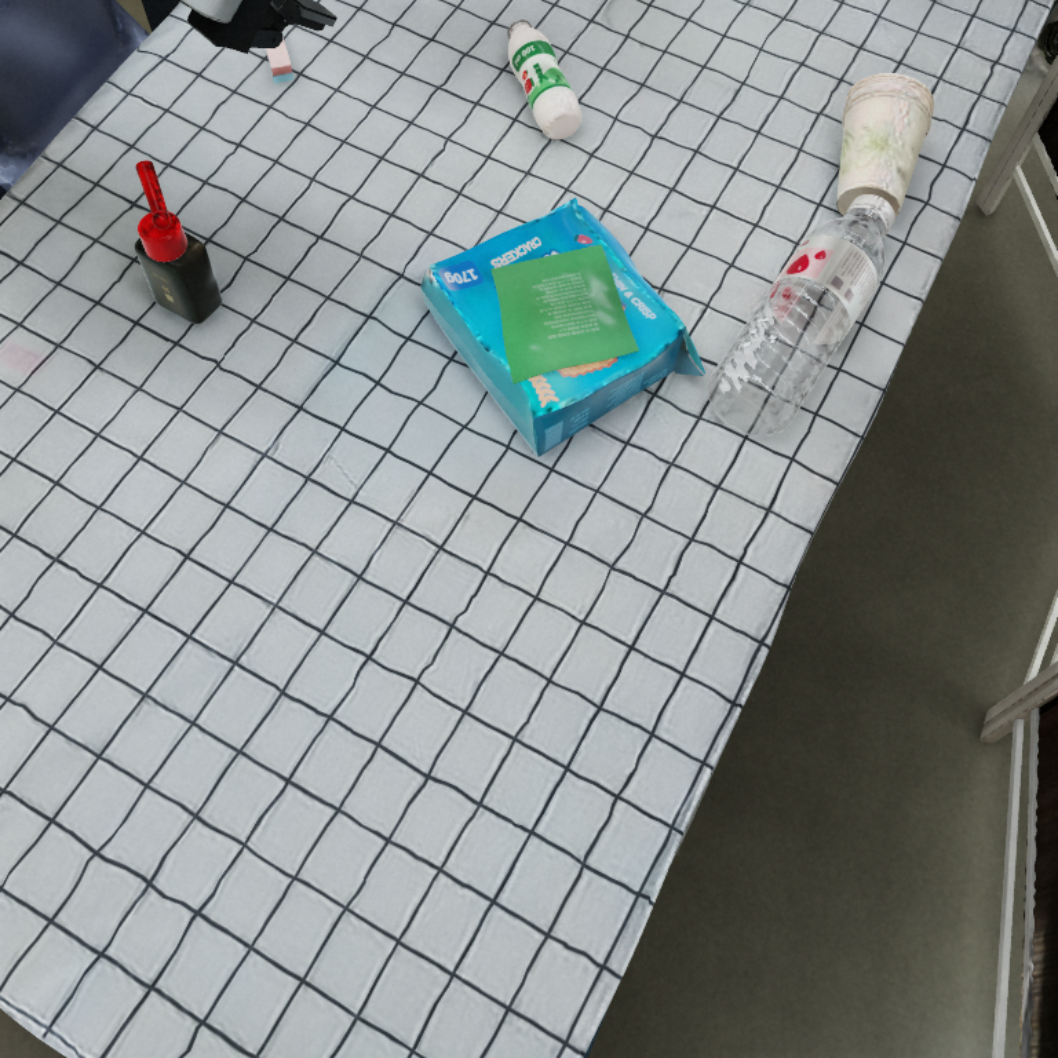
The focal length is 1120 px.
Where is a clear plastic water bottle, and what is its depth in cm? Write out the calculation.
Location: (810, 317)
Opposite edges: (764, 295), (840, 343)
Size in pixels = sqrt((840 - 764)**2 + (343 - 295)**2) = 90 px
Real size ~ 6.6 cm
Depth = focal length * real size / size in pixels = 1120 * 6.6 / 90 = 82.1 cm
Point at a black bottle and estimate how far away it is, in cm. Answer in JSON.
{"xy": [168, 287], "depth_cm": 83.5}
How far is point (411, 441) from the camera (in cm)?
83.1
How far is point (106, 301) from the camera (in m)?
0.881
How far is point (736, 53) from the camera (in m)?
1.011
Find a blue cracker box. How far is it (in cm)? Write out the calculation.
Location: (652, 320)
Opposite edges: (512, 228), (604, 414)
Size in pixels = sqrt((604 - 512)**2 + (414 - 228)**2) = 208 px
Real size ~ 16.1 cm
Depth = focal length * real size / size in pixels = 1120 * 16.1 / 208 = 86.7 cm
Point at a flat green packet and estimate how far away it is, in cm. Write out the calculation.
Location: (586, 310)
Opposite edges: (502, 326), (618, 296)
Size in pixels = sqrt((618 - 502)**2 + (326 - 296)**2) = 120 px
Real size ~ 8.9 cm
Depth = focal length * real size / size in pixels = 1120 * 8.9 / 120 = 83.1 cm
